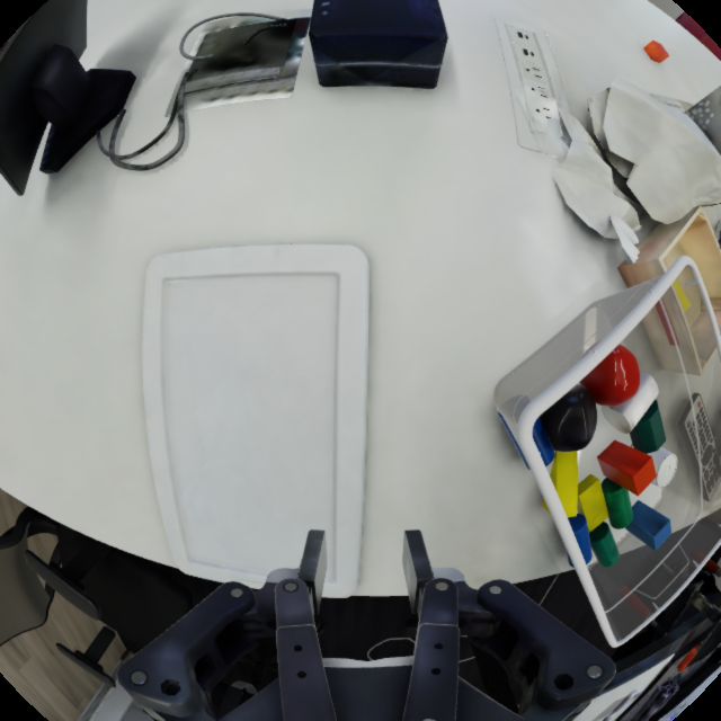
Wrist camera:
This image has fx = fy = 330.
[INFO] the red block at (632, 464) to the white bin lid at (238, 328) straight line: 37 centimetres
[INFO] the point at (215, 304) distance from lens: 25 centimetres
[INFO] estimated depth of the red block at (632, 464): 22 centimetres
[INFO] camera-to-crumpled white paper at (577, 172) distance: 24 centimetres
